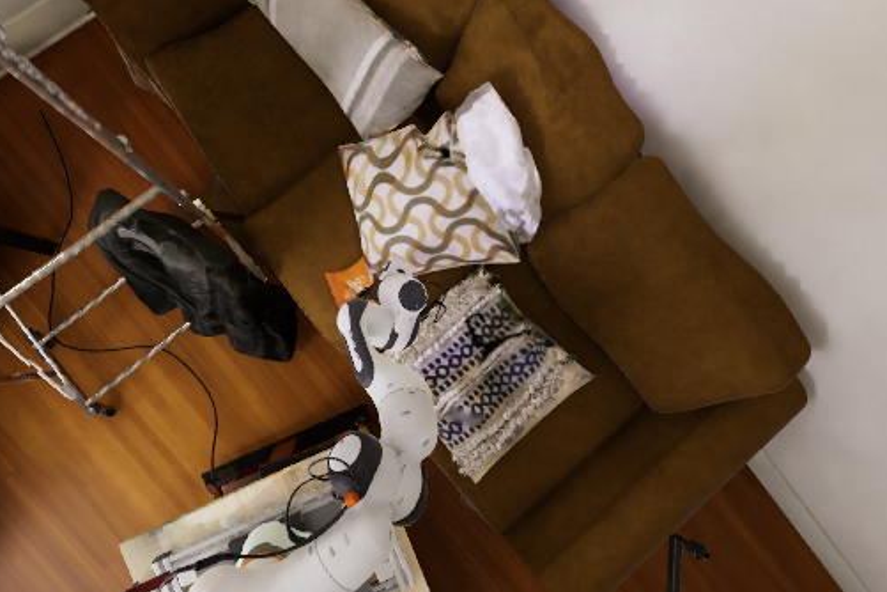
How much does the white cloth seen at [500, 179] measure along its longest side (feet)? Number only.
1.3
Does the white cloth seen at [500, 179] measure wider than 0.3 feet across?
yes
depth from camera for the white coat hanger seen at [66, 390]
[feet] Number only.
4.2
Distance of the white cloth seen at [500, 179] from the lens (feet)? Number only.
4.5
